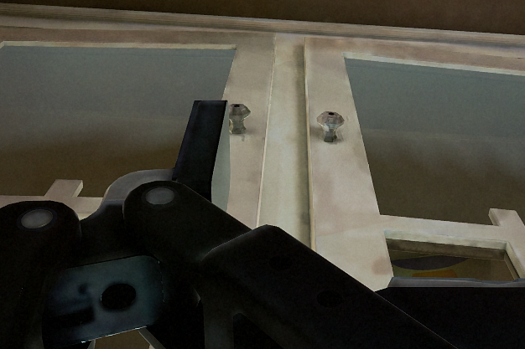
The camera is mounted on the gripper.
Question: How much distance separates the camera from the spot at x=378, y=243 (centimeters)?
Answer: 57.4 centimetres.

